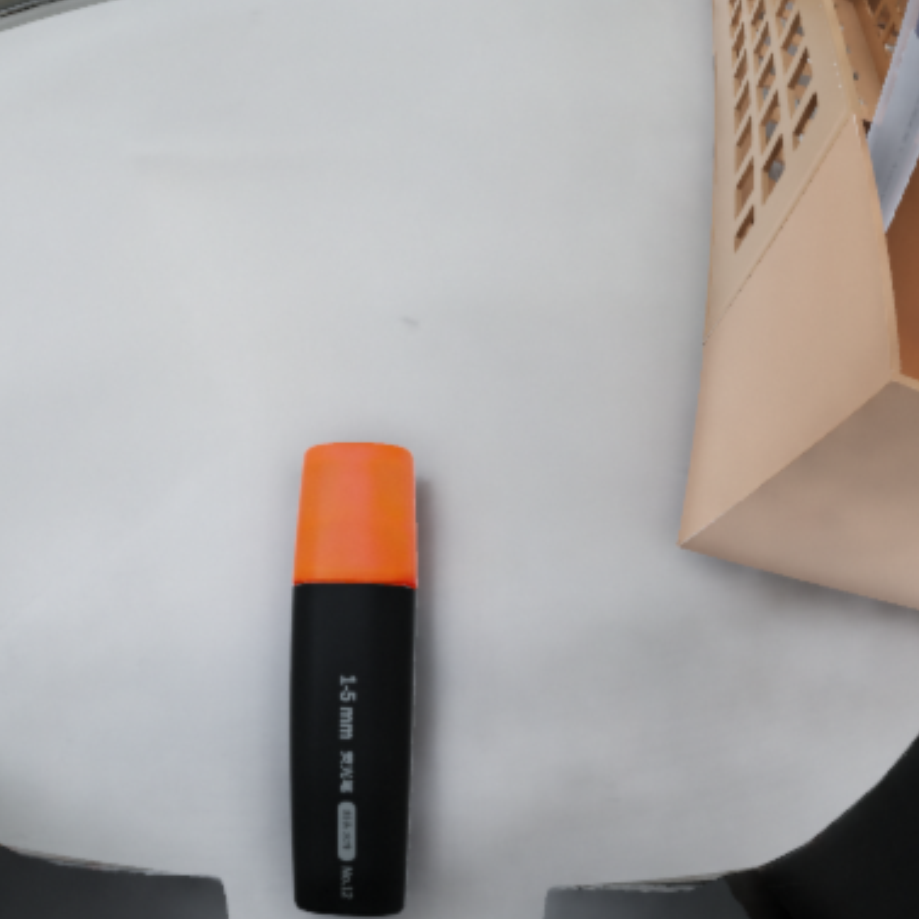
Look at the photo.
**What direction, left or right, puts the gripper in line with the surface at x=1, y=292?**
left

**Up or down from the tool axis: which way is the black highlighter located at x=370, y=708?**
up

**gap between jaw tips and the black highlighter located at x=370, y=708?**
approx. 41mm

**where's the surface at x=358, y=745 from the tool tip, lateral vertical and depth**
left 6mm, up 5mm, forward 36mm

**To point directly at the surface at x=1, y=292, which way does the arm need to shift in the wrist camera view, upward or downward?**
up

